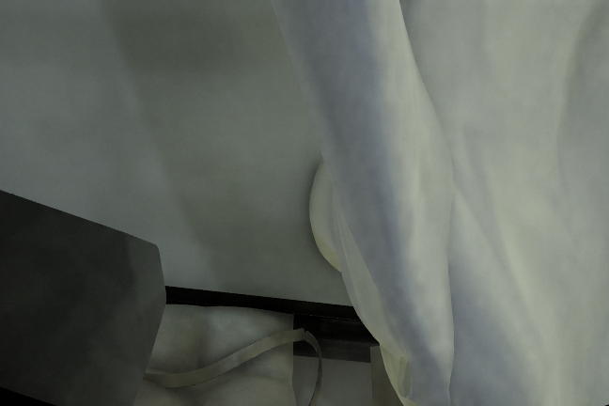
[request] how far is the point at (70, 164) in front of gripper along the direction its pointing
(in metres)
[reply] 0.342 metres
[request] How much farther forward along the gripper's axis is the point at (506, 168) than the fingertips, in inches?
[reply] 6.5 inches
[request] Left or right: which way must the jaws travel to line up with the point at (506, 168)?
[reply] right
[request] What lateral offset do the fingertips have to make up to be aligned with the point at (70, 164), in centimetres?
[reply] left by 19.3 centimetres
